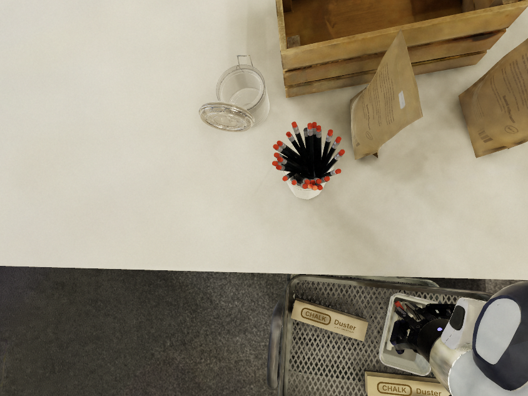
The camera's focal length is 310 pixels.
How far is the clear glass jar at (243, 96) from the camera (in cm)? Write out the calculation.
True size ≈ 13.2 cm
Endpoints: (221, 130), (260, 72)
Size in pixels = √((260 - 221)² + (130 - 72)²) = 70 px
Distance from the camera = focal length · true size / size in pixels = 310 · 13.2 / 70 = 58.5 cm
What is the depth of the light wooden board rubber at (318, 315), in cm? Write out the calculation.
True size ≈ 14.8 cm
Endpoints: (292, 307), (366, 330)
Size in pixels = √((366 - 292)² + (330 - 307)²) = 77 px
Distance from the camera = focal length · true size / size in pixels = 310 · 14.8 / 77 = 59.6 cm
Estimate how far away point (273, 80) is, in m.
0.64
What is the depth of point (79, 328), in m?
1.46
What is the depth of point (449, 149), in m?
0.56
